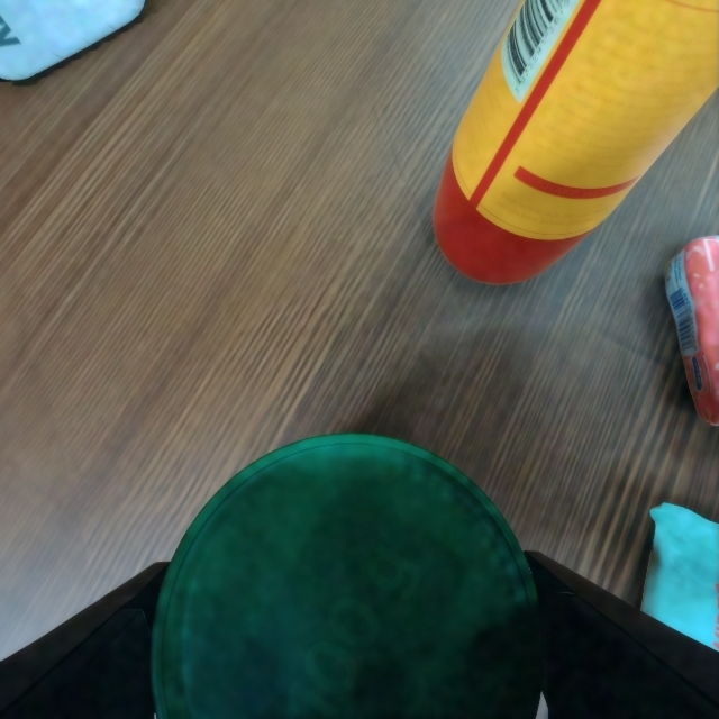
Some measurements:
what's the gap in depth from the point at (570, 542) to the point at (192, 142)
=> 0.03 m
Depth of the point at (685, 308) from the viewer?
=> 0.18 m
What's the camera depth reading for the point at (280, 713)?
=> 0.07 m
the point at (615, 396) vs the point at (457, 73), which is further away
=> the point at (457, 73)
Along the viewing direction, how far away is the point at (445, 426)?
=> 0.17 m
